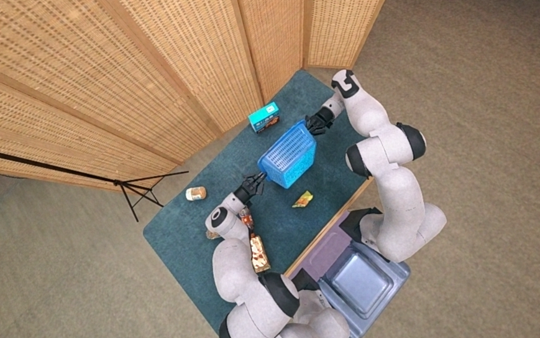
i need the depth for the blue basket located at <286, 173>
a. 33.4 in b. 16.3 in
a.
distance camera the spot at pixel <224, 326>
a. 20.3 in b. 38.8 in c. 10.6 in
a.
Okay, the spot at pixel <383, 224> versus the spot at pixel <289, 201>: which one's closer to the camera?
a. the spot at pixel <383, 224> b. the spot at pixel <289, 201>
a.
